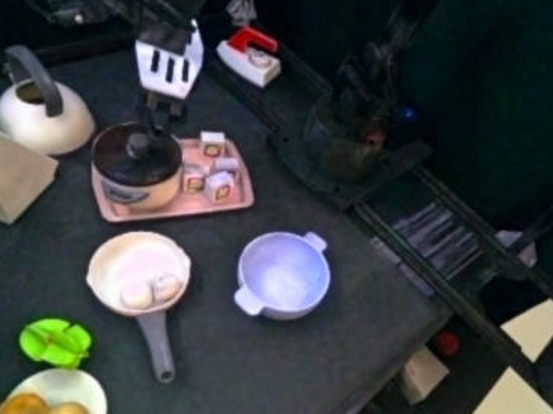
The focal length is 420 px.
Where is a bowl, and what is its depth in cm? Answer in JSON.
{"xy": [300, 270], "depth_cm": 60.1}
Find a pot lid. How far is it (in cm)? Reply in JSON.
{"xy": [134, 163], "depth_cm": 54.8}
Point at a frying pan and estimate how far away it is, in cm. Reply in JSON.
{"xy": [110, 274], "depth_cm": 53.5}
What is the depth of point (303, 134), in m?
0.717
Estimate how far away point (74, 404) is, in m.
0.424
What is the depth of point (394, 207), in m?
0.730
